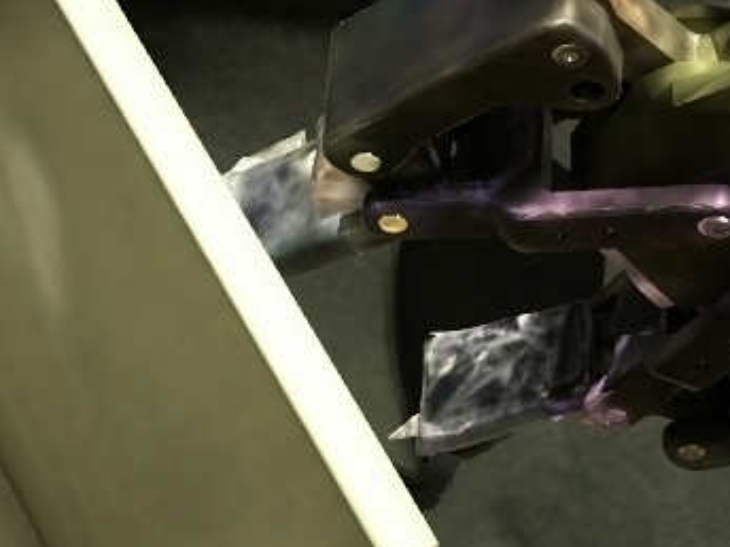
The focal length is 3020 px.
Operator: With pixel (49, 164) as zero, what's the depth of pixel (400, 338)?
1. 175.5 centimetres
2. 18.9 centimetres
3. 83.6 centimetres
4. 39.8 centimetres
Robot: 1. 175.5 centimetres
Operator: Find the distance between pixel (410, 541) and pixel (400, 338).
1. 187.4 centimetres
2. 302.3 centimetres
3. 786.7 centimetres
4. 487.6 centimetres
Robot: 1. 187.4 centimetres
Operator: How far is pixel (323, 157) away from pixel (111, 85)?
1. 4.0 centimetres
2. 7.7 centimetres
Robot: 1. 4.0 centimetres
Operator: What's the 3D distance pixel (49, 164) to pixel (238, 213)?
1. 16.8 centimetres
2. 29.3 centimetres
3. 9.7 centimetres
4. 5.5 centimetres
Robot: 3. 9.7 centimetres
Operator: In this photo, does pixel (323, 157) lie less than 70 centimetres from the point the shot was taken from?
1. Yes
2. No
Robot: 1. Yes
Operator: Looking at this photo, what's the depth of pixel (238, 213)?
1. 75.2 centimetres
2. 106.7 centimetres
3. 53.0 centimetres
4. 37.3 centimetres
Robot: 3. 53.0 centimetres
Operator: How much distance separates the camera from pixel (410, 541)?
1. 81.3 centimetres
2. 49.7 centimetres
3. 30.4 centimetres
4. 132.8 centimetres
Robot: 2. 49.7 centimetres
